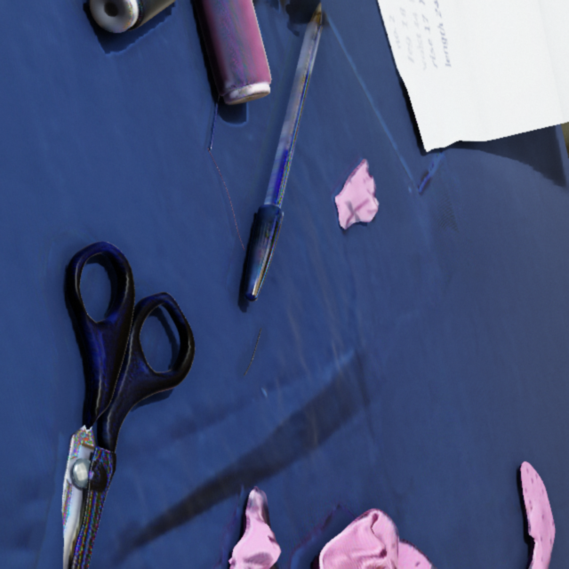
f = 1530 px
Query: What depth would a depth sensor at the camera report for the small pink scrap at (360, 203) (metres)? Just the number.
Result: 0.708
Query: What's the range from the camera to the spot at (535, 105) (metres)? Just the number.
Result: 0.833
Query: How far is the pink thread spool at (222, 24) from where the picture was taken (metres)? Just the number.
Result: 0.616
Query: How far is the pink thread spool at (222, 24) away from the spot at (215, 263) (metres)? Just the number.
Result: 0.097
Query: What's the depth of the black handled scissors at (86, 475) in this frame (metres)? Just the number.
Result: 0.517
Query: what's the real distance the clear pen at (272, 192) to the black handled scissors at (86, 475)
(Unit: metres) Just the number.
Result: 0.171
Query: Is the clear pen at (272, 192) less than 0.5 meters from the camera? (Y/N)
Result: N
